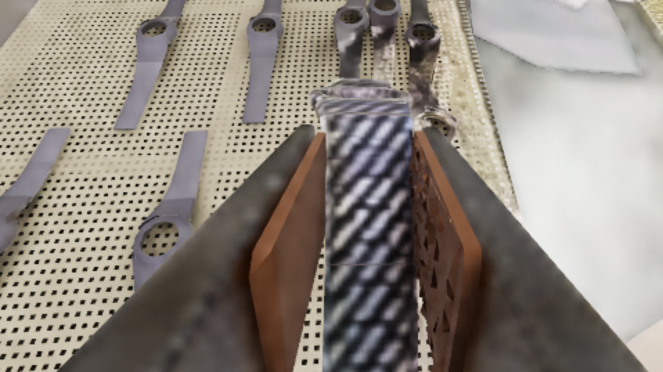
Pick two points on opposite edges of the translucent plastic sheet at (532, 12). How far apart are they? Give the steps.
Real size: about 16.8 cm
Edge pixels: (470, 9), (617, 18)
Size in pixels = sqrt((617 - 470)^2 + (18 - 9)^2) = 147 px
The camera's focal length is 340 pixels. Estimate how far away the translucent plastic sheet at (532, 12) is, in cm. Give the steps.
Distance = focal length * real size / size in pixels = 340 * 16.8 / 147 = 38.9 cm
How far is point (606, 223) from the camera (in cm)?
25.9
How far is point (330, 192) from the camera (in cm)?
7.8
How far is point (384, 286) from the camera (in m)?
0.071
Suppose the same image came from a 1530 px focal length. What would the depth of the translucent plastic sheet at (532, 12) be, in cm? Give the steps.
Distance = focal length * real size / size in pixels = 1530 * 16.8 / 147 = 174.9 cm
